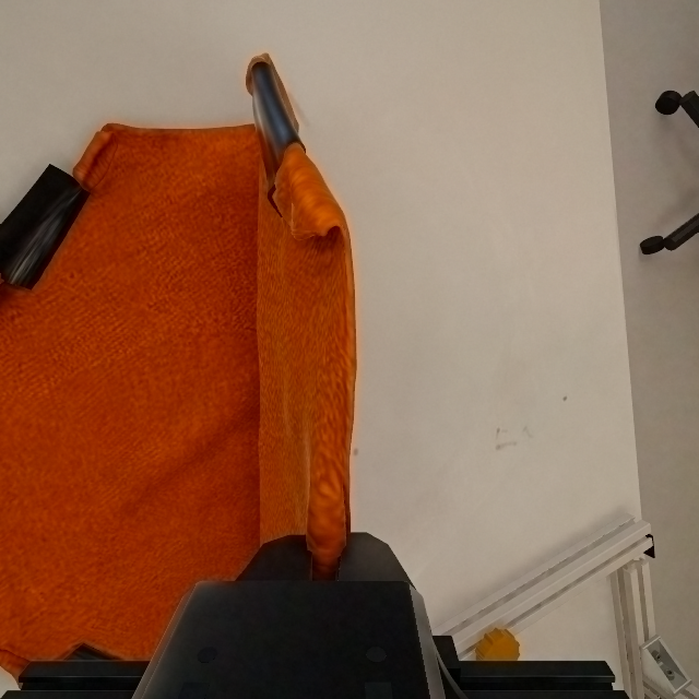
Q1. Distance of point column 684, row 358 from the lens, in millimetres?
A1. 1541 mm

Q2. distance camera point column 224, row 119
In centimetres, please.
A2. 24.1 cm

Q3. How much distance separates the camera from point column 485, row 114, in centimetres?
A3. 29.8 cm

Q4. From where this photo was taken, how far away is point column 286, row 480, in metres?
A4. 0.173 m

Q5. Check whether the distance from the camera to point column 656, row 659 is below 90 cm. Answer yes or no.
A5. yes

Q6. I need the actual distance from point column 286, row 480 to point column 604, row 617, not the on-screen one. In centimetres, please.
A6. 35.8 cm

